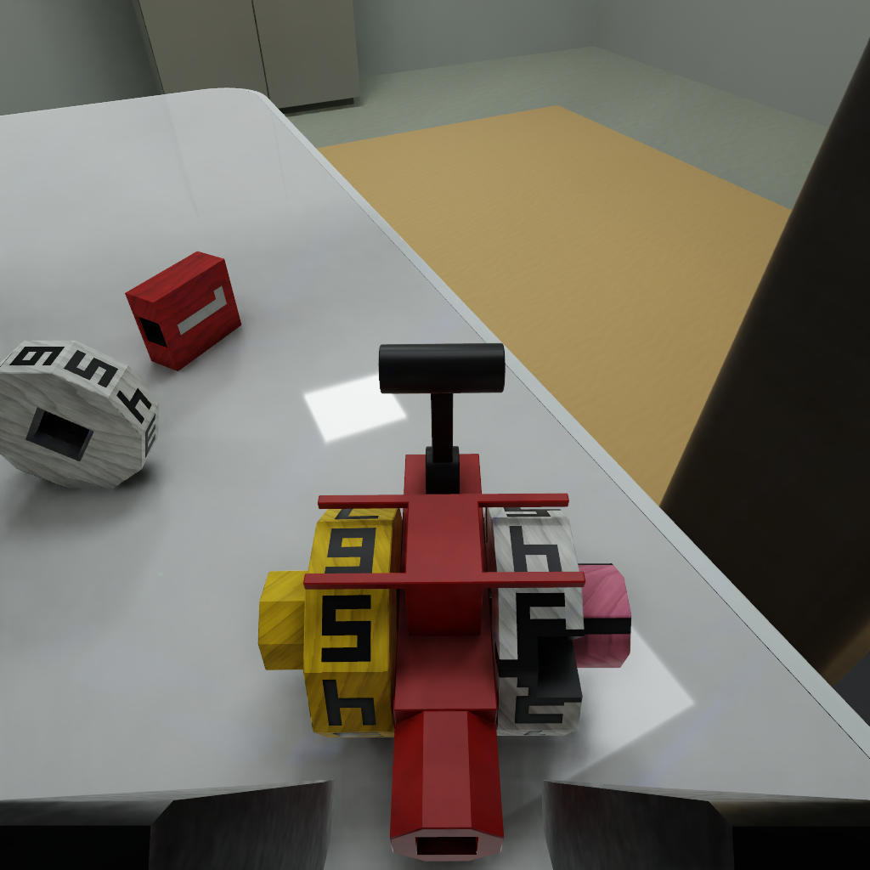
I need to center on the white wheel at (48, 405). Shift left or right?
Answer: left
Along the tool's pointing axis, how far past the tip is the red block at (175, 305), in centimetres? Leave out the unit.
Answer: 14.6
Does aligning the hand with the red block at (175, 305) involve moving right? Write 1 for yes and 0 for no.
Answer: 0
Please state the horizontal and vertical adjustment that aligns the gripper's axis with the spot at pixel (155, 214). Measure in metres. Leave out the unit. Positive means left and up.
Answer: [+0.204, +0.277]
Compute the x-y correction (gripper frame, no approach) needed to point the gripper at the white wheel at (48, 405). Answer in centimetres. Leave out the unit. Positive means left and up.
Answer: [+14.2, +10.1]
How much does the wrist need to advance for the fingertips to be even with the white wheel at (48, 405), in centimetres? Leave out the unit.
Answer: 7.9
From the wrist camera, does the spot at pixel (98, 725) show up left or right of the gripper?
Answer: left
